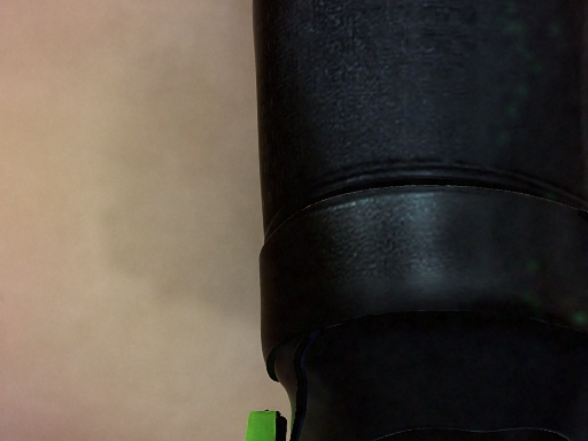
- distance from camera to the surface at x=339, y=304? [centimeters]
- Around 10.4 centimeters.
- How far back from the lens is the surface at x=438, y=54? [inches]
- The camera is 4.6 inches from the surface at x=438, y=54.
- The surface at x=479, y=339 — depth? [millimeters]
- About 97 millimeters.
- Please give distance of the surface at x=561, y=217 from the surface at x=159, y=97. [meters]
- Around 0.163 meters.
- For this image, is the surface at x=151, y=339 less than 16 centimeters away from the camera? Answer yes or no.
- no
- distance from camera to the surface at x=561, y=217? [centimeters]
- Approximately 11.1 centimeters.
